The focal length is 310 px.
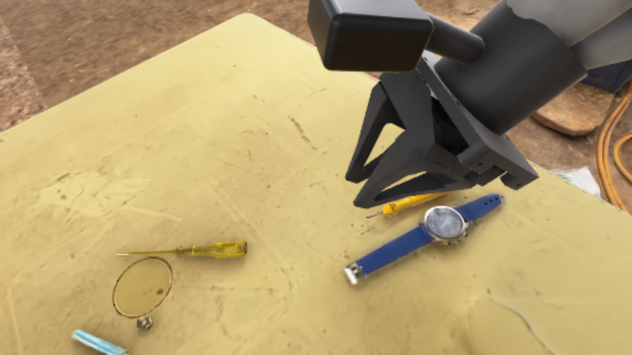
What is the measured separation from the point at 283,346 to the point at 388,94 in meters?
0.191

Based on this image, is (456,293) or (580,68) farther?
(456,293)

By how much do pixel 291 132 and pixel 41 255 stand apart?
0.890ft

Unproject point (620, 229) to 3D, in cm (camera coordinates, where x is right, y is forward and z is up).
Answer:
(24.5, 24.7, -4.2)

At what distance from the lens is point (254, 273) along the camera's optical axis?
258 millimetres

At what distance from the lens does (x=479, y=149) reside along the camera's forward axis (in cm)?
13.6

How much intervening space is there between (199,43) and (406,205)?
0.419 meters

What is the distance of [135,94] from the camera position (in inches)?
16.80

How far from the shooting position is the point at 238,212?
29.5 cm

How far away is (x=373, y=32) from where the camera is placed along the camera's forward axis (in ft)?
0.368

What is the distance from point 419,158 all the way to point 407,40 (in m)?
0.063

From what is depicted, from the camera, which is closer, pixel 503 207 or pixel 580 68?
pixel 580 68

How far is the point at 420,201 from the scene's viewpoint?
27.2 cm

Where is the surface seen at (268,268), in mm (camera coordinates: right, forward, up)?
(-40, 259, -77)

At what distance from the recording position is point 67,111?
420 millimetres

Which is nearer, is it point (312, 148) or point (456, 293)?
point (456, 293)

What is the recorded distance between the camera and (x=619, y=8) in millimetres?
119
